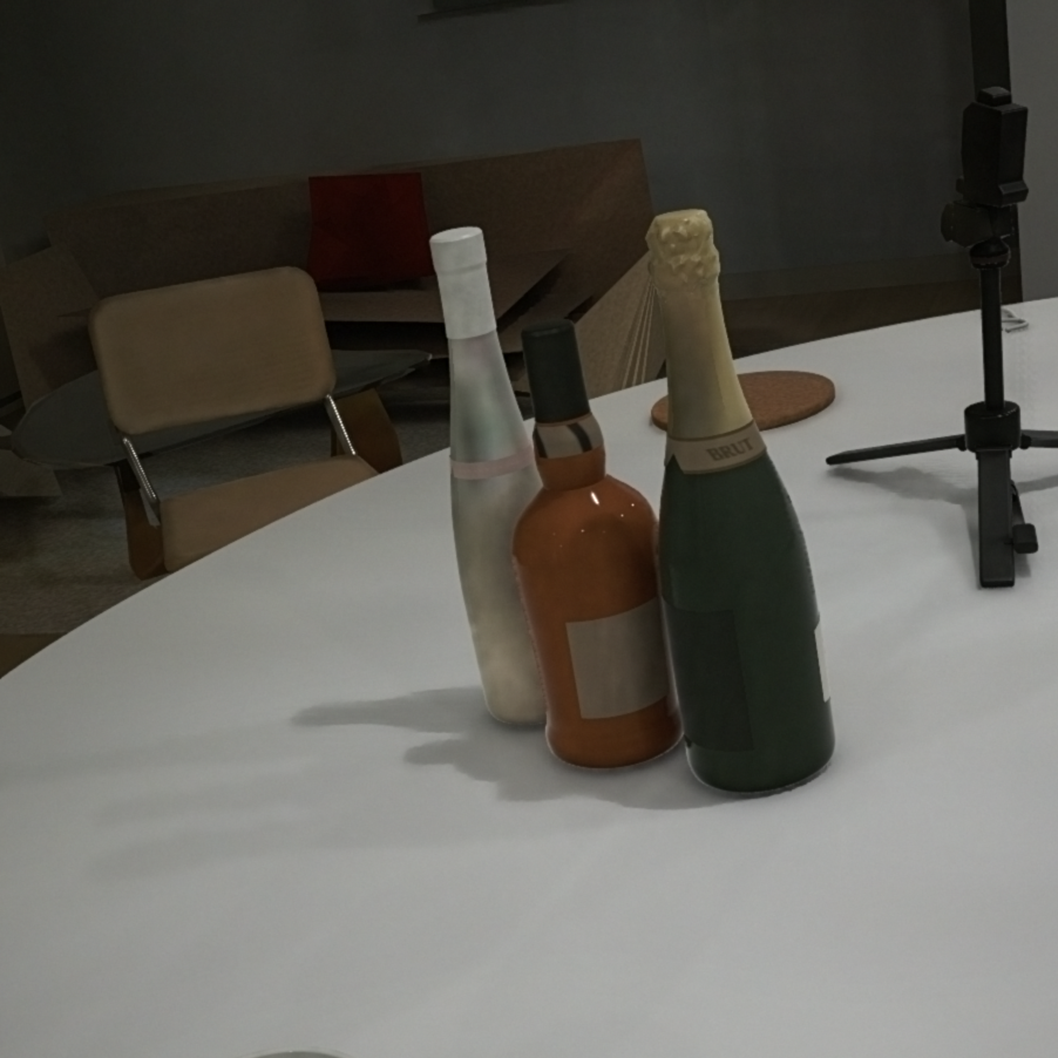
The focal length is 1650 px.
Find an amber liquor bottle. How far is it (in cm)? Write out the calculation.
Pixel: (618, 624)
Opposite edges: (559, 319), (612, 768)
Size in pixels = √((612 - 559)² + (768 - 319)²) = 452 px
Physical size ≈ 26.1 cm
Distance from the camera = focal length × physical size / size in pixels = 1650 × 26.1 / 452 = 95.3 cm
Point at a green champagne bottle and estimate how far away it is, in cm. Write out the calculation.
Pixel: (752, 524)
Opposite edges: (677, 211), (770, 790)
Size in pixels = √((770 - 677)² + (790 - 211)²) = 586 px
Physical size ≈ 31.6 cm
Distance from the camera = focal length × physical size / size in pixels = 1650 × 31.6 / 586 = 89.0 cm
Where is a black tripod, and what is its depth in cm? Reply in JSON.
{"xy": [992, 110], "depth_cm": 114.3}
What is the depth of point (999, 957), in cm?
74.7
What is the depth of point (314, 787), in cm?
100.7
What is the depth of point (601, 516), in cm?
92.0
